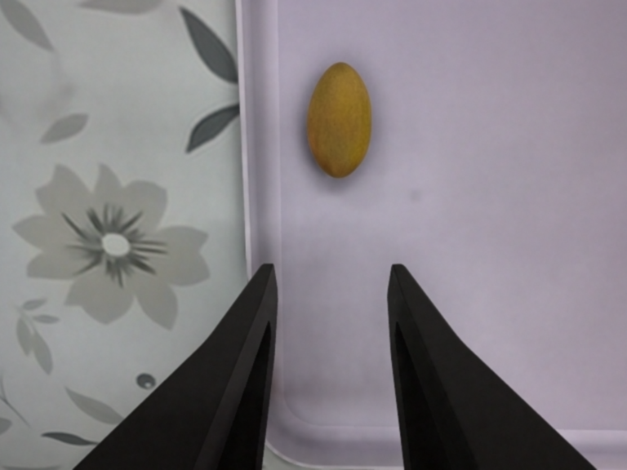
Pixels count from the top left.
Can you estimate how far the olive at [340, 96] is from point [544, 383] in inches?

around 6.2 inches

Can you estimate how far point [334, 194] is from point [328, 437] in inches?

around 4.6 inches

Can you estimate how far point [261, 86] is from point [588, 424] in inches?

around 8.3 inches

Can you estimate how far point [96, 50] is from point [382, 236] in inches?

around 5.1 inches

